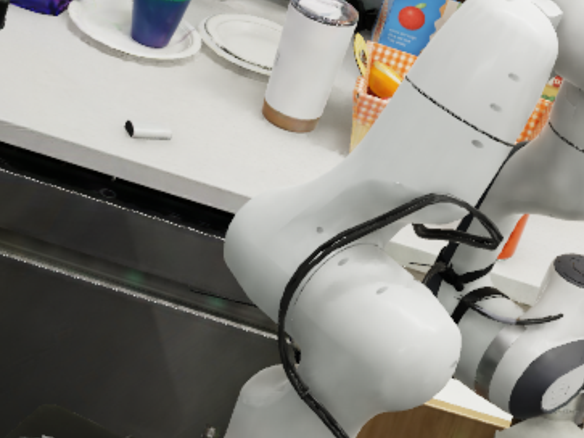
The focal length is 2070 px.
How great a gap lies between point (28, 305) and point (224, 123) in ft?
1.093

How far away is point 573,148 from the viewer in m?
1.880

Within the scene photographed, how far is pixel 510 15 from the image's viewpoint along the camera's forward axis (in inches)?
67.61

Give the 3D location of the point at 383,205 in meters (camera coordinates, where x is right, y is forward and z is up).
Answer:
(0.078, 1.760, 0.012)

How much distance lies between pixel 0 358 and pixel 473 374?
786 mm

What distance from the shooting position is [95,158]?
2.462 m

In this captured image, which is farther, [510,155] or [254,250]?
[510,155]

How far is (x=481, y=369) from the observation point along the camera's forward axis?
2009 mm

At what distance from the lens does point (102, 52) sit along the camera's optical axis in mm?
2686

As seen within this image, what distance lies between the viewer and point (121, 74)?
2646mm

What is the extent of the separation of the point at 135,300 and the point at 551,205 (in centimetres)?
76.0

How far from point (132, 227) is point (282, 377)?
683 mm

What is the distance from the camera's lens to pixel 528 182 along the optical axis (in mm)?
1934

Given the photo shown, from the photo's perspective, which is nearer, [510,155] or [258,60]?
[510,155]

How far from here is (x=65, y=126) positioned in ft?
8.138

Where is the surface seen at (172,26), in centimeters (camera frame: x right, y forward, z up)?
(-15.5, 272.3, 25.1)

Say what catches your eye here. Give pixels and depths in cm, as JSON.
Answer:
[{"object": "dark blue cup", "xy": [153, 23], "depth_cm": 271.0}]

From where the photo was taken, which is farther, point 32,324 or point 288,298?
point 32,324
